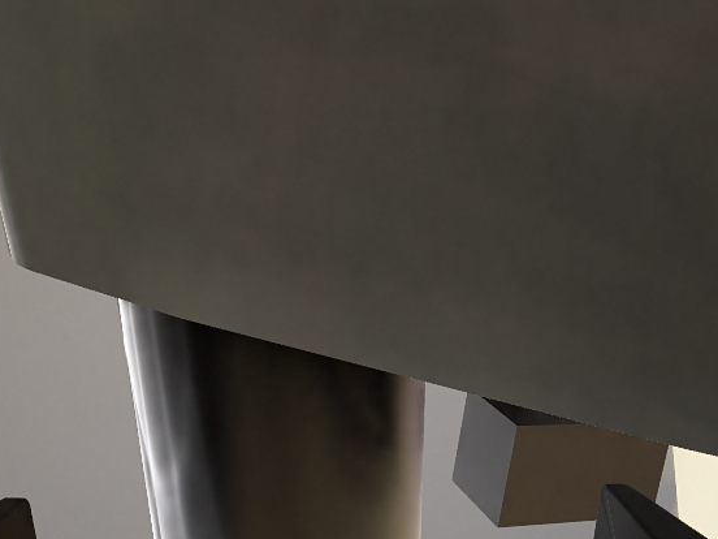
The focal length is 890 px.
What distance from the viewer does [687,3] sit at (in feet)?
0.16

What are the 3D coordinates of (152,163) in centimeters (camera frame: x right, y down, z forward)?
(-1.5, -0.8, 6.4)

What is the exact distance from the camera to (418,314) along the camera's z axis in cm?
6.5

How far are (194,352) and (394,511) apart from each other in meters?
0.03

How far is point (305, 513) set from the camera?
88mm

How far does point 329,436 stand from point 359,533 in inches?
0.60

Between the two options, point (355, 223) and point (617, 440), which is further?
point (617, 440)

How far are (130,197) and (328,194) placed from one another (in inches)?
0.62

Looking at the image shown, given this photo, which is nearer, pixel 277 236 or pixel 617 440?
pixel 277 236

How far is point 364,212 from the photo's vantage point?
0.200ft

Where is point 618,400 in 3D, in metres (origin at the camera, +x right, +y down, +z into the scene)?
(0.018, 0.009, 0.064)

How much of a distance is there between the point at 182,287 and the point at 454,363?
22 millimetres

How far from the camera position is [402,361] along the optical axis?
0.07 m

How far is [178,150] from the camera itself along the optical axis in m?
0.06

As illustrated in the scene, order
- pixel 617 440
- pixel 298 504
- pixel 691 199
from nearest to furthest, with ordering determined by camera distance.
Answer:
pixel 691 199, pixel 298 504, pixel 617 440

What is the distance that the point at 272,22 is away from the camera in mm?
55

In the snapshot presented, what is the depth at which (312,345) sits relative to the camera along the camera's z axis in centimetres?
6.9

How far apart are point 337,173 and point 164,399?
0.03m

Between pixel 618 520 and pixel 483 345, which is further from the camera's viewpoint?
pixel 618 520

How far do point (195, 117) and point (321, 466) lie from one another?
3.8cm

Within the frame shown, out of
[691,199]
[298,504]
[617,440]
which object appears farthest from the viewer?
[617,440]

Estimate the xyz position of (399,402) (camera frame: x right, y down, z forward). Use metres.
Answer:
(0.004, 0.013, 0.088)

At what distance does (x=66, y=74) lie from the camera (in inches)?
2.43
